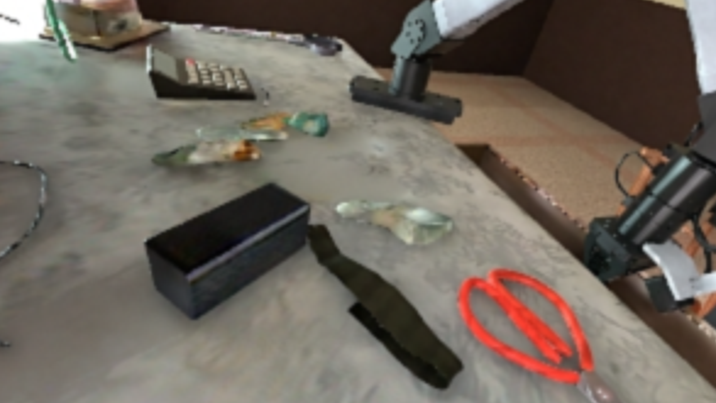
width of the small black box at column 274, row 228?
6.7 centimeters.

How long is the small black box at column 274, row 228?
13.3 centimeters.

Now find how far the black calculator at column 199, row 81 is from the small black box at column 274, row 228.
39.2 centimeters.

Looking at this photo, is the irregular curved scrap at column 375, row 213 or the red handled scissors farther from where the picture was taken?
The irregular curved scrap.

